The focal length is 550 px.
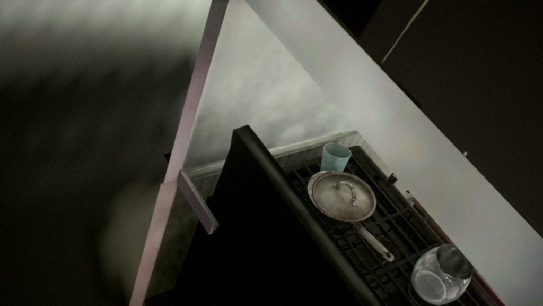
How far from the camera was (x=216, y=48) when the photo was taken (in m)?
1.331

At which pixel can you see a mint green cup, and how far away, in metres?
(334, 161), 1.689 metres

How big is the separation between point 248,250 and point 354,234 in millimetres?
343

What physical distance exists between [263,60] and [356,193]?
1.592ft

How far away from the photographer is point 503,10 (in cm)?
72.9

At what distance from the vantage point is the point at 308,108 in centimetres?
176.8

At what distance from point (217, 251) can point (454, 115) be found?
3.439 ft

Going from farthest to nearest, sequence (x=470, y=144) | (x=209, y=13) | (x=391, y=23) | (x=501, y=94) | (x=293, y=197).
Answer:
(x=293, y=197) > (x=209, y=13) > (x=391, y=23) > (x=470, y=144) > (x=501, y=94)

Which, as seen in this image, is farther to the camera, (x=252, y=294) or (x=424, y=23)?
(x=252, y=294)

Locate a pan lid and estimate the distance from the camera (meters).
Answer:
(333,194), 1.610 meters

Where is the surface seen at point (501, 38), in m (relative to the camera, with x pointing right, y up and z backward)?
(0.310, 0.154, -0.739)

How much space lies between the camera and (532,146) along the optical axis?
735 mm

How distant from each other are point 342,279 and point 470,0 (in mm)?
701

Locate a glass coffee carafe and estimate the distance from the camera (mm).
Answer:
(426,279), 1530 mm

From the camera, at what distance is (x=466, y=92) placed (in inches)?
31.43

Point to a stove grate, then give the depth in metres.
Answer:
(357, 149), 1.956 metres

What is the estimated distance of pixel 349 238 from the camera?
5.693 feet

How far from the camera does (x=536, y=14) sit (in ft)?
2.278

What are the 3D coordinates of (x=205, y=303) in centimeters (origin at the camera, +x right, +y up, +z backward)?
(-22.3, -50.8, -185.1)

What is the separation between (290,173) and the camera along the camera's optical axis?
1.781 metres

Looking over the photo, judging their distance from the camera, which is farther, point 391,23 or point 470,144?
point 391,23
